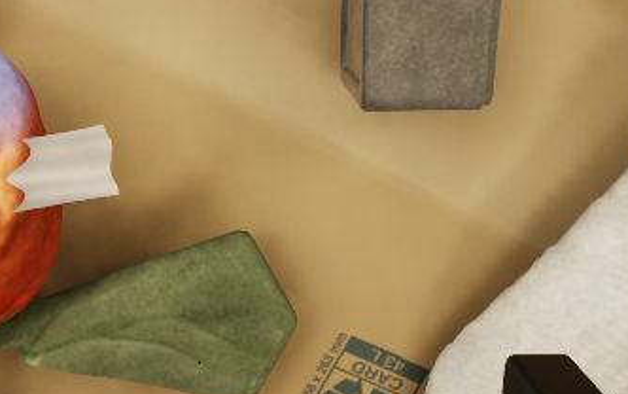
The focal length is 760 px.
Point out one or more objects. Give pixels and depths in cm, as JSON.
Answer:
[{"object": "gray rectangular block", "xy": [426, 31], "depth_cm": 16.2}]

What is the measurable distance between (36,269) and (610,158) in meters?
0.163

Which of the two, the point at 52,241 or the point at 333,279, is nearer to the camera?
the point at 52,241

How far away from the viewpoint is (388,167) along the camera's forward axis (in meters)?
0.225

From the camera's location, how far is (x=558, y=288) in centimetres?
21.6

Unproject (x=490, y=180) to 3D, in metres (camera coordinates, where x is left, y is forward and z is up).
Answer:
(-0.051, 0.228, 0.005)

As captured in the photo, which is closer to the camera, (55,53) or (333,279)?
(55,53)

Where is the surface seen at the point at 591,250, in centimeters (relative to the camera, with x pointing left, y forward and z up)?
(-7.4, 21.3, -1.5)

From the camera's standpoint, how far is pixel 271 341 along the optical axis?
0.700 feet

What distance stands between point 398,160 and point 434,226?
0.077ft

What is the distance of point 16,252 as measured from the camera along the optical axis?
0.534ft

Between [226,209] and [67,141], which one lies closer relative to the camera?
[67,141]

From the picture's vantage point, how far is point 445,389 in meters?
0.236

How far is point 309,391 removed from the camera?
244 mm

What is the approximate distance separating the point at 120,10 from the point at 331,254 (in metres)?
0.094

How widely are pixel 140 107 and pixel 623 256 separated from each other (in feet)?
0.449

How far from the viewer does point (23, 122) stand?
158 mm

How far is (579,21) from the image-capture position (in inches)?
8.53
